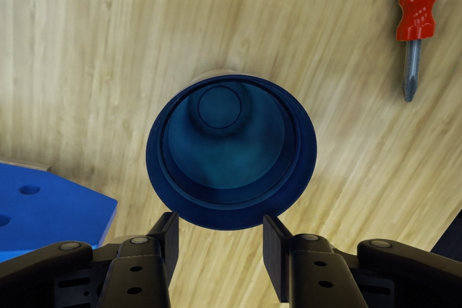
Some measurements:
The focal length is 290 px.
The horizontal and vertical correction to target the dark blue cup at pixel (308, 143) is 45 millimeters to the right and 44 millimeters up.
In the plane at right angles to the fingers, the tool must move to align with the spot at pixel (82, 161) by 128 millimeters to the left and 28 millimeters up.
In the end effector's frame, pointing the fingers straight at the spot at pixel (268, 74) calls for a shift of 43 millimeters to the right and 103 millimeters up.
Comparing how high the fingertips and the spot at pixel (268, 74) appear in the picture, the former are lower.
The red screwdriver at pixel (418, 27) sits 213 millimeters from the gripper's fingertips.
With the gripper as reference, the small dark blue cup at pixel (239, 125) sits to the right.
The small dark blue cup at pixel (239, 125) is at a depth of 241 millimeters.
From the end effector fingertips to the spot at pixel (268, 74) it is 159 millimeters.
